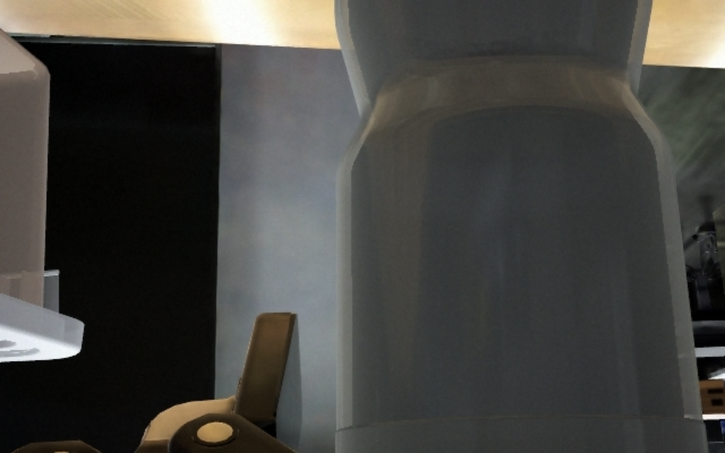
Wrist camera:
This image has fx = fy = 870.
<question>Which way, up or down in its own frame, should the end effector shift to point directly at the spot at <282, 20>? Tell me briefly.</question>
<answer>Move the gripper up.</answer>
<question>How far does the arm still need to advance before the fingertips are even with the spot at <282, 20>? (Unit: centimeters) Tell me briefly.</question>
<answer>Close to 30 cm.</answer>
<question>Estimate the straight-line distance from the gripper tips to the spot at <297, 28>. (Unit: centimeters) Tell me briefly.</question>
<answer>I'd put it at 31 cm.</answer>
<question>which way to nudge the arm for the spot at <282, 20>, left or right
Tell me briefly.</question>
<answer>Left, as far as I can tell.</answer>
